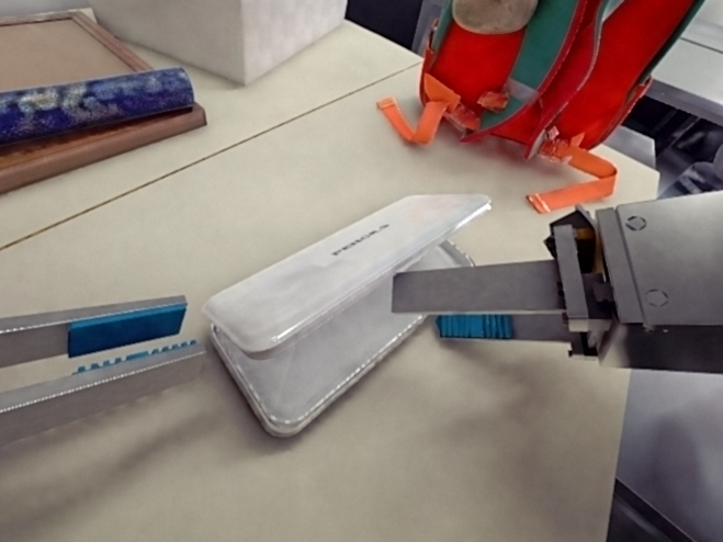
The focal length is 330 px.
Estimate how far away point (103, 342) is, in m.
0.154
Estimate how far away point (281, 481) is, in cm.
17.8
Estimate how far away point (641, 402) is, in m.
1.082
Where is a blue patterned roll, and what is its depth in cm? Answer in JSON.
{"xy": [98, 98], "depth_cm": 28.1}
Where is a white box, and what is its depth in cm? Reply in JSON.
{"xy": [319, 322], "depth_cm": 15.6}
